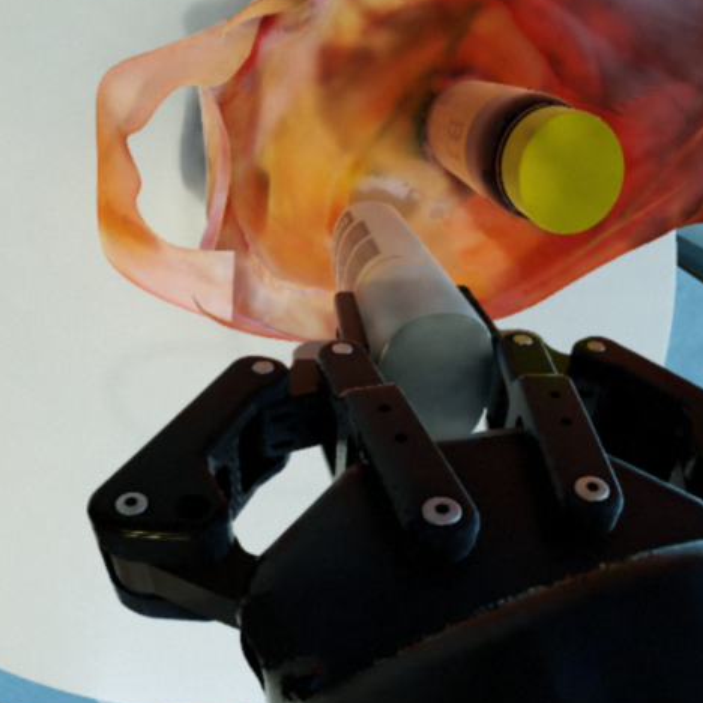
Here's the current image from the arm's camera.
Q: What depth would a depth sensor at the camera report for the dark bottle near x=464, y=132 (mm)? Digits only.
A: 189
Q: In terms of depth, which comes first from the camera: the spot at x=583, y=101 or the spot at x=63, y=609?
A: spot at x=583, y=101
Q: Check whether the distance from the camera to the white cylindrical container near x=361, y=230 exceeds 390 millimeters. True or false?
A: False
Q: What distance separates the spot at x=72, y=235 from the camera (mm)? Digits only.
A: 254
